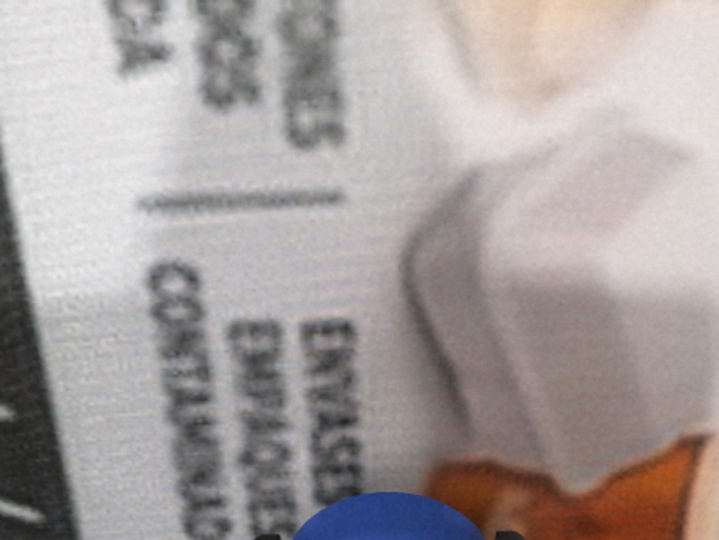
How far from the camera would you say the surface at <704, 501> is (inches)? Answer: Roughly 4.4 in.
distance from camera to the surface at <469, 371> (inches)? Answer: Roughly 4.2 in.
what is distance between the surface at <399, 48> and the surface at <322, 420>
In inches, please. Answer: Roughly 2.0 in.
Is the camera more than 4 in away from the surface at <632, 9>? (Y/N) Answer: N.
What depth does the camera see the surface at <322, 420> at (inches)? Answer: Roughly 4.3 in.
